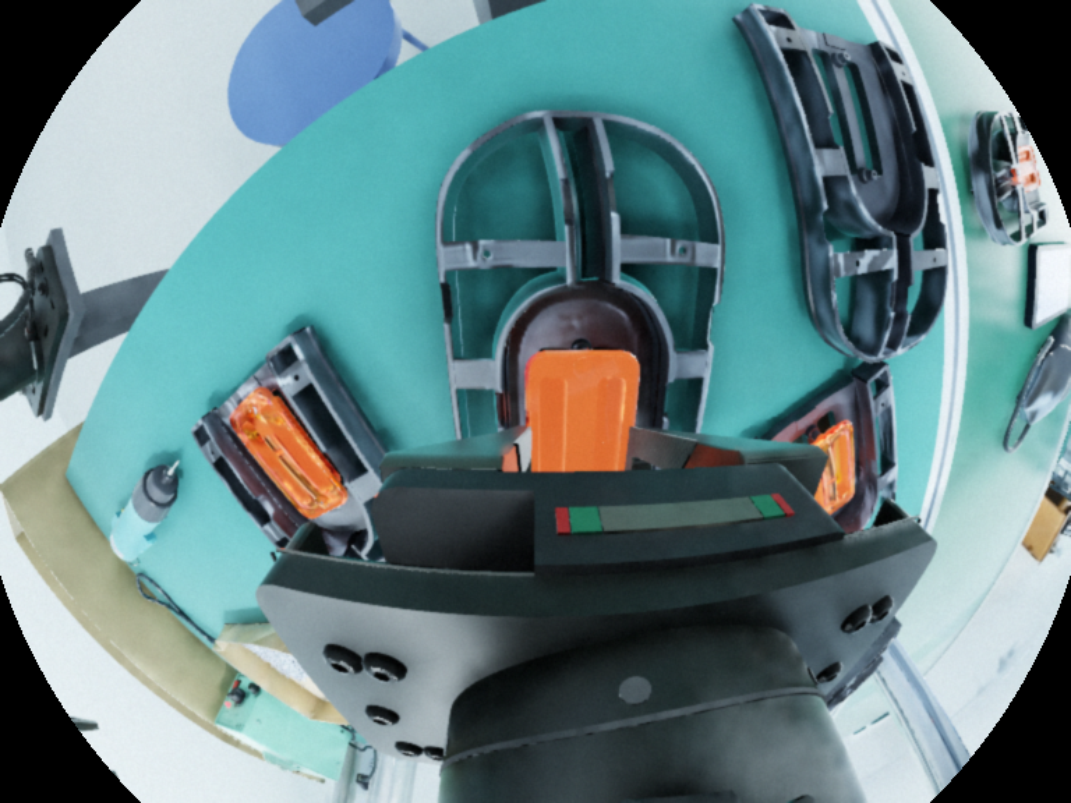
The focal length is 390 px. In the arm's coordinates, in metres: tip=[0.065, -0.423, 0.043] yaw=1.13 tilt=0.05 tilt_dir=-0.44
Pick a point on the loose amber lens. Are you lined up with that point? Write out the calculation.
Loose amber lens: pixel (311, 473)
Where the gripper would land: (572, 417)
Offset right in the picture ≈ -0.125 m
Offset up in the picture ≈ -0.029 m
Picture right, in the arm's axes = (cos(yaw), sin(yaw)) = (cos(1.13), sin(1.13)) = (0.427, 0.904)
Picture up, in the arm's axes = (-sin(yaw), cos(yaw)) = (-0.904, 0.427)
Move = offset right * picture right + offset up * picture up = -0.125 * (0.427, 0.904) + (-0.029) * (-0.904, 0.427) = (-0.027, -0.125) m
New position = tip + move = (0.065, -0.423) + (-0.027, -0.125) = (0.038, -0.548) m
Length of the move = sqrt((-0.027)^2 + (-0.125)^2) = 0.128 m
Lined up (within 0.02 m)? 0.128 >= 0.02, so no
